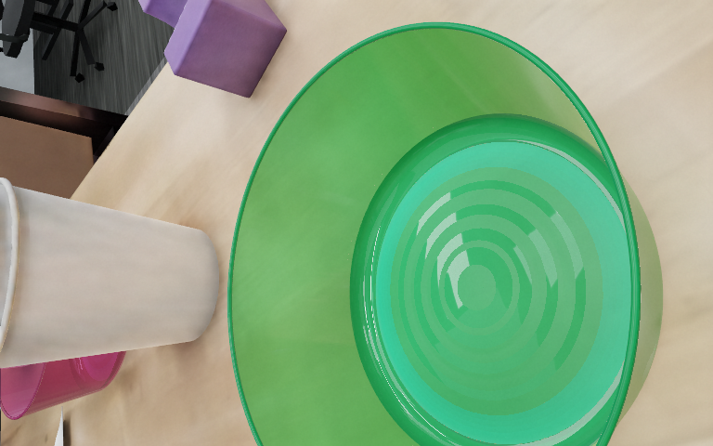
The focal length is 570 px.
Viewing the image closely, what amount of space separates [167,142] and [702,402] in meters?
0.29

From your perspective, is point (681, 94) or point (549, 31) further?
point (549, 31)

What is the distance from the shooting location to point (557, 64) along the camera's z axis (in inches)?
6.15

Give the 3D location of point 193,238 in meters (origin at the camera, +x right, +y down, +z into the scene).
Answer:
(-0.077, 0.007, 0.270)

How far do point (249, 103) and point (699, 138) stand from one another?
193 mm

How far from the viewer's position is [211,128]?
11.50 inches

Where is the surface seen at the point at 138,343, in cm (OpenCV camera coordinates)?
(-9.7, 5.3, 25.2)

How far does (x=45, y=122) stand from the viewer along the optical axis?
1027mm

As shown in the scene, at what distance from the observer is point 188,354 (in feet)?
0.93

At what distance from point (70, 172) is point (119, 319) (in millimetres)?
875

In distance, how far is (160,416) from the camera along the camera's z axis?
0.974ft

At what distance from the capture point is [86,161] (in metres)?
1.03

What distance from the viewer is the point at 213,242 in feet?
0.91

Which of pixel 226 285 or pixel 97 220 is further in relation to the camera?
pixel 226 285

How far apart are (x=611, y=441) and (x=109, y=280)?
0.19 meters

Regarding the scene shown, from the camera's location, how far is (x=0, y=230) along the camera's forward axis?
0.666 ft

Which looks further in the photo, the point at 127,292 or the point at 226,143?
the point at 226,143
